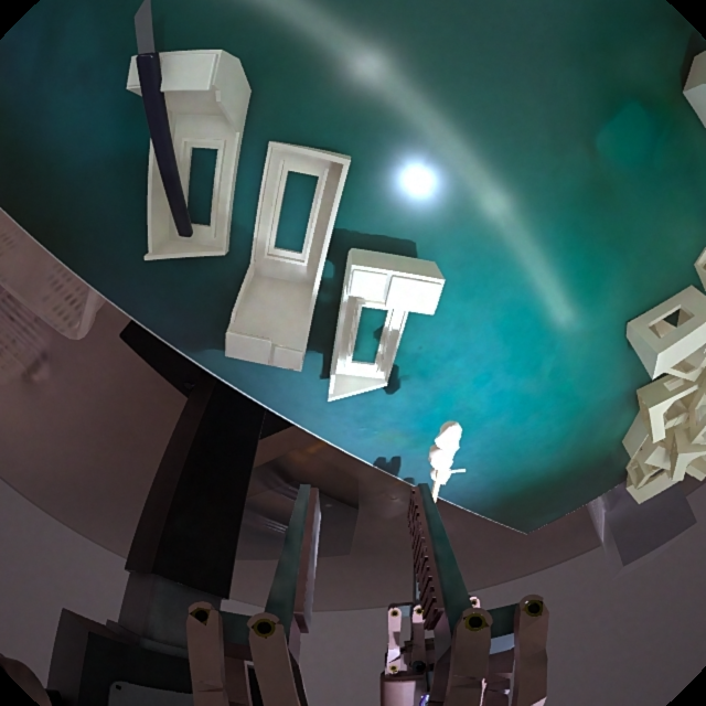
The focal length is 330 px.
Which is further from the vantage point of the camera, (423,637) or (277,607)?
(423,637)

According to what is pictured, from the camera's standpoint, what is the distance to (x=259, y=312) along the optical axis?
0.19 m

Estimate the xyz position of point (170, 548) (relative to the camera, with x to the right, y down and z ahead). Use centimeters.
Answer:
(-25.7, 27.6, 34.9)

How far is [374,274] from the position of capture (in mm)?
148

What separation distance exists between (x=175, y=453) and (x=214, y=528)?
0.516 ft

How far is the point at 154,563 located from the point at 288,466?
1255 millimetres

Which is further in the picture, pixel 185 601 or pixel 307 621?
pixel 185 601

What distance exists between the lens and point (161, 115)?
3.89 inches

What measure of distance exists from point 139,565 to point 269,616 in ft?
1.54

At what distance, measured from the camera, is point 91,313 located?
1.210ft

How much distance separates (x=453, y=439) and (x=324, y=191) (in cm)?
15.1

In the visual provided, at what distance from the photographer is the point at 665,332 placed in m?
0.23

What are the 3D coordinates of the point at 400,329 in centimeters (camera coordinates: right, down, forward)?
(3.4, -1.7, 22.6)

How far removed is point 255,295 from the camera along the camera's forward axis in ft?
0.63

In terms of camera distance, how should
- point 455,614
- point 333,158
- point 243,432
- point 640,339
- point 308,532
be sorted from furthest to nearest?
point 243,432, point 640,339, point 333,158, point 308,532, point 455,614

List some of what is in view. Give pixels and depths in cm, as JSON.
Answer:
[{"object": "white plastic bracket", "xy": [692, 299], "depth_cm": 18.7}, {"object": "craft knife", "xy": [161, 142], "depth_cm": 11.2}]

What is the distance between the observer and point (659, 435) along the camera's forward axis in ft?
0.80

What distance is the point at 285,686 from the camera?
0.05 m
